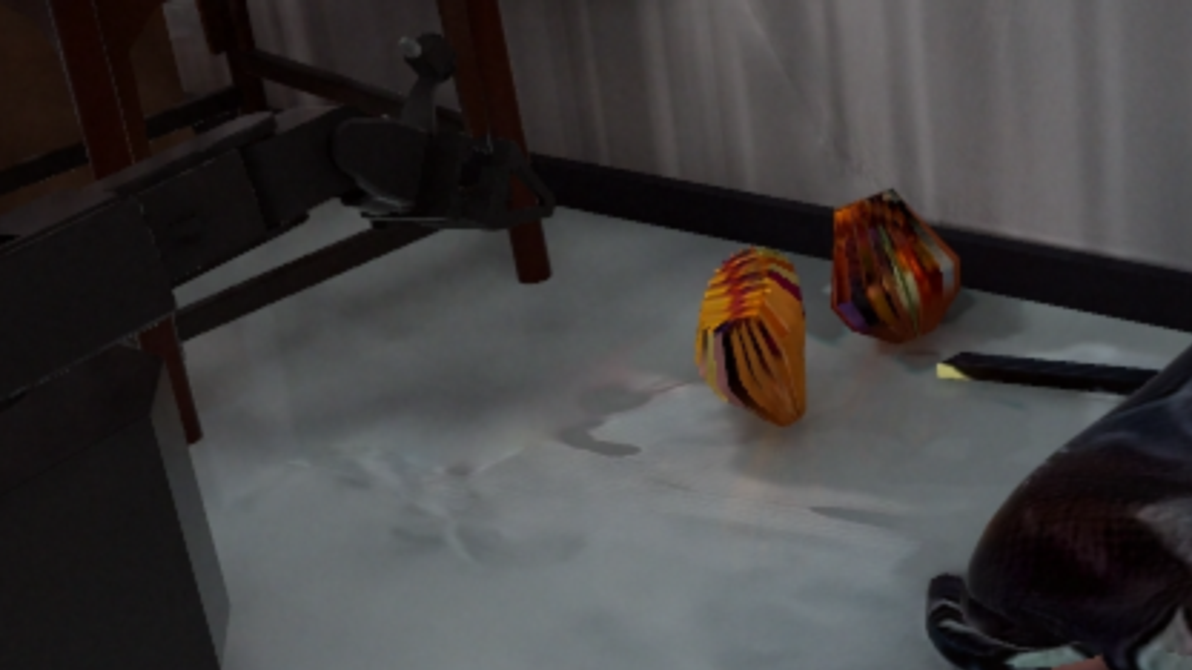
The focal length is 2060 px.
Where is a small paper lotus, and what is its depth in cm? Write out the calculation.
Location: (909, 302)
Edge pixels: (895, 192), (895, 342)
Apparent size = 342 - 192 = 150 px
Real size: about 13.1 cm
Distance = focal length * real size / apparent size = 2060 * 13.1 / 150 = 179.9 cm
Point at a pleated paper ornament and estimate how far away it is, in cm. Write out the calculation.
Location: (766, 299)
Edge pixels: (696, 336), (804, 336)
Apparent size = 804 - 696 = 108 px
Real size: about 9.1 cm
Distance = focal length * real size / apparent size = 2060 * 9.1 / 108 = 173.6 cm
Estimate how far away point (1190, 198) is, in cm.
173.9
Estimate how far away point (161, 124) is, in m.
2.31
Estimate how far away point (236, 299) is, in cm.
183.5
